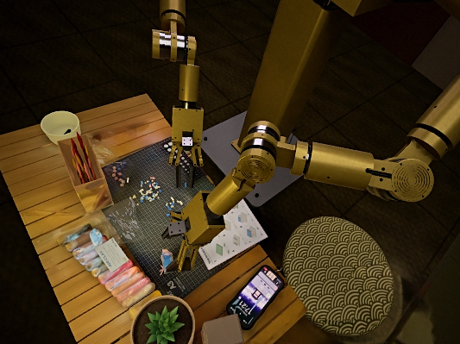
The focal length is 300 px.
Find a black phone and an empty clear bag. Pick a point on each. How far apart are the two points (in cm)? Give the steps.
Black phone: at (267, 286), depth ≈ 78.8 cm
Empty clear bag: at (113, 218), depth ≈ 78.7 cm
Gap in the image plane ≈ 44.8 cm
Depth gap = 78.8 - 78.7 = 0.1 cm
Distance = √(gap in the image plane² + depth gap²) = √(44.8² + 0.1²) = 44.8 cm
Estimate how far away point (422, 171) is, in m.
0.503
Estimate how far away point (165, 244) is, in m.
0.798
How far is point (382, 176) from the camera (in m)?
0.516
